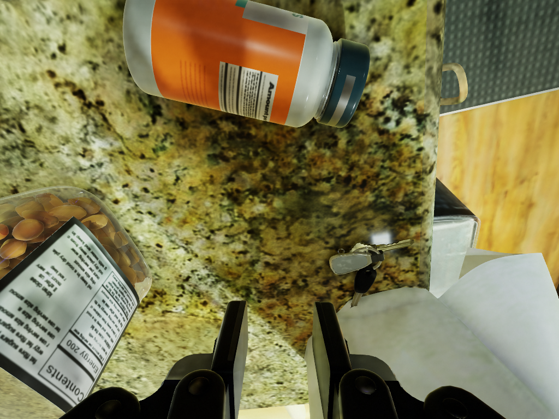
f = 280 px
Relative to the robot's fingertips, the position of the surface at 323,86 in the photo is higher.
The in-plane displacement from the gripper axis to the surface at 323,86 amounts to 1.9 cm to the right and 9.6 cm up.
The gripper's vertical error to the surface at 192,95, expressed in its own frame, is 9.3 cm up.
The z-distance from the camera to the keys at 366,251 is 23.2 cm.
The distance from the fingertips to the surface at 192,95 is 10.8 cm.
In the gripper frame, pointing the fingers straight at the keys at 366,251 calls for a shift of 7.2 cm to the right and 1.4 cm down.
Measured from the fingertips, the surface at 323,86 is 10.3 cm away.
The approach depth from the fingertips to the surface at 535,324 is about 8.5 cm.
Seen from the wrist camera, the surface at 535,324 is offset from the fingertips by 19.2 cm to the right.
